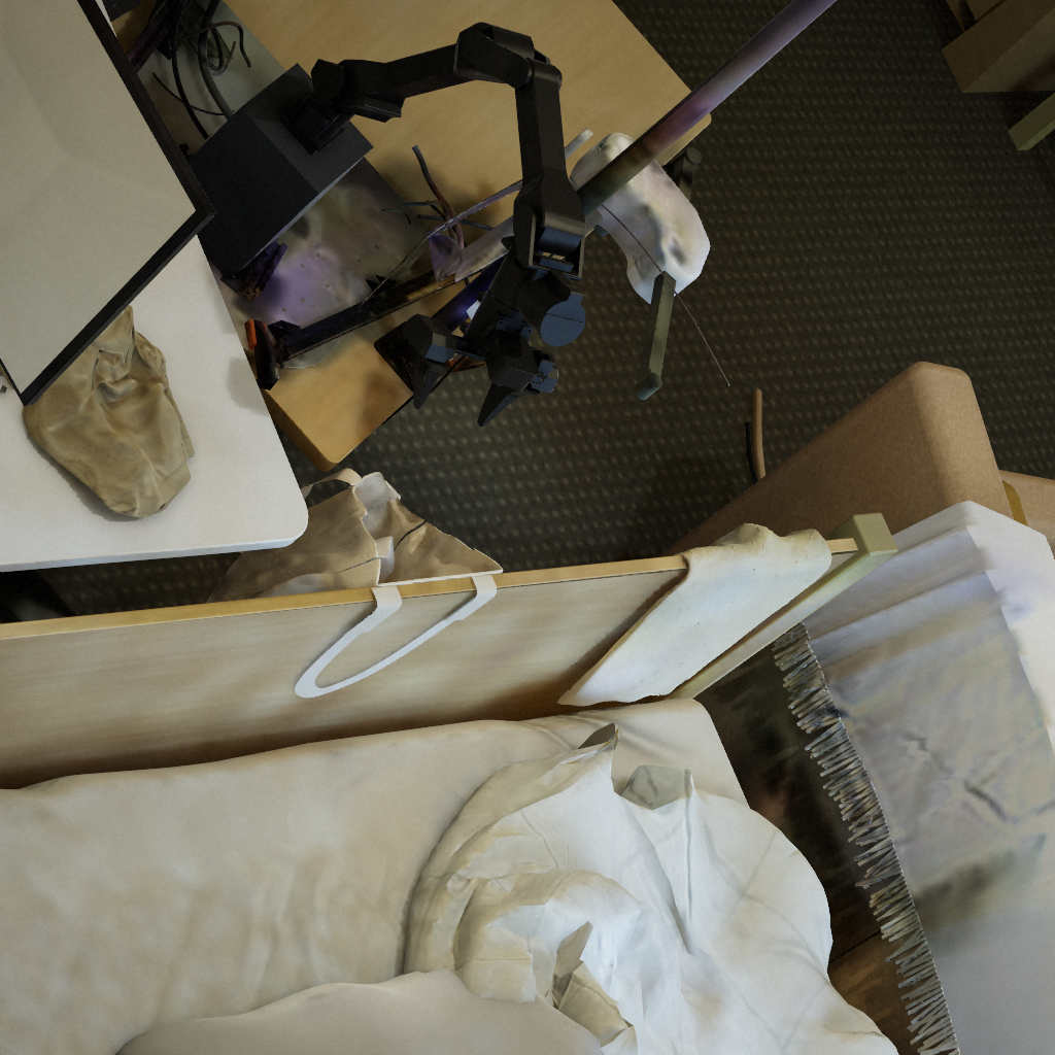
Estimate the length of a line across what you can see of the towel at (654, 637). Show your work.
Actual size: about 36.8 cm
Edge pixels: (567, 704), (793, 531)
Size in pixels = sqrt((793 - 567)^2 + (704 - 531)^2) = 285 px
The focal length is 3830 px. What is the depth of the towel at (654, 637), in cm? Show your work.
Distance = focal length * actual size / size in pixels = 3830 * 36.8 / 285 = 494.5 cm
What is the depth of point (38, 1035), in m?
4.159
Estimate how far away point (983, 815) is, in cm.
528.1
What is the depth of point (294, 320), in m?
4.798
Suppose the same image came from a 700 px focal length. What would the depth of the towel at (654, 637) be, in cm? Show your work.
Distance = focal length * actual size / size in pixels = 700 * 36.8 / 285 = 90.4 cm
